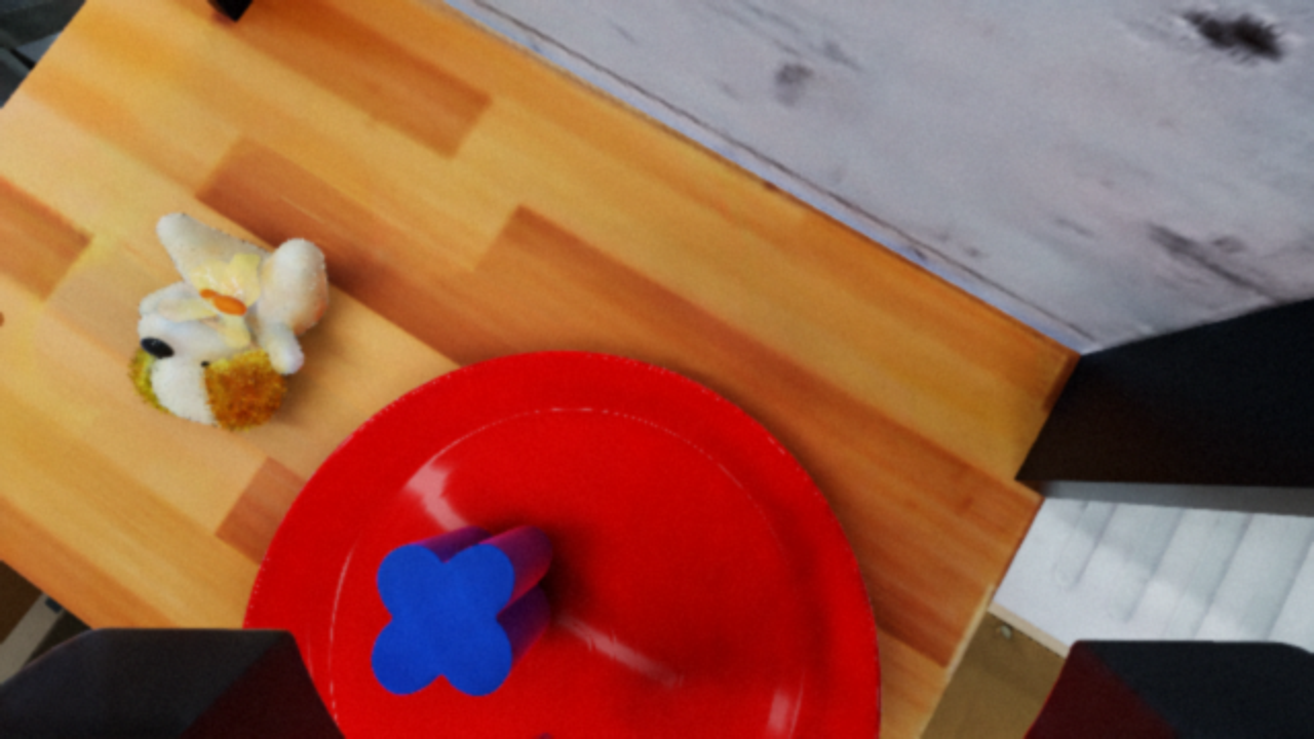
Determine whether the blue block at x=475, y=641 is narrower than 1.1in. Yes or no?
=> no
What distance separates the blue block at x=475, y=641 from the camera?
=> about 13.4cm
